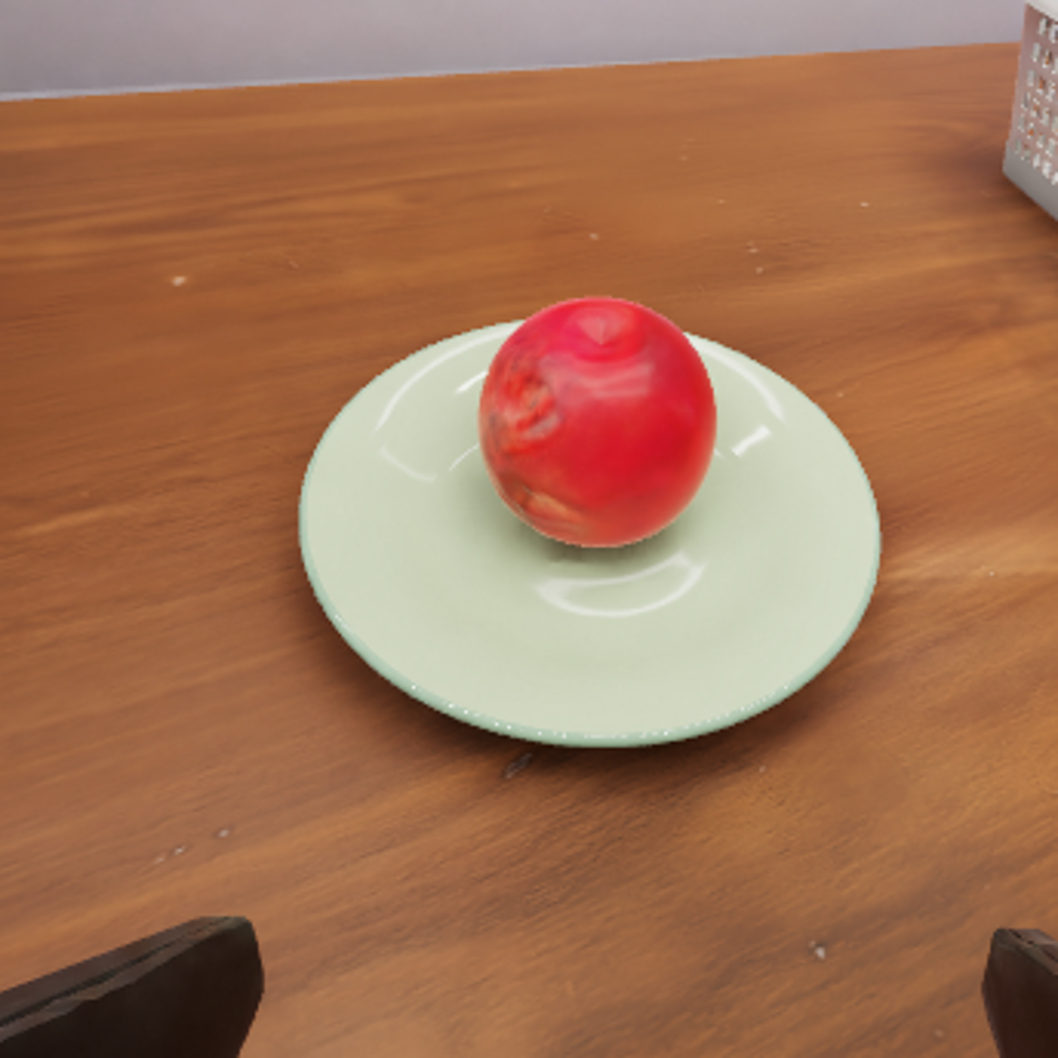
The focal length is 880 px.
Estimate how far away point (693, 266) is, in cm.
43.8
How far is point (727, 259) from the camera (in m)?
0.45
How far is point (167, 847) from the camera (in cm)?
21.4
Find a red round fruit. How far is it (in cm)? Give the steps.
Position in the image: (610, 422)
Edge pixels: (596, 298), (596, 547)
Apparent size = 547 - 298 = 249 px
Real size ~ 7.6 cm
Distance = focal length * real size / apparent size = 880 * 7.6 / 249 = 26.9 cm
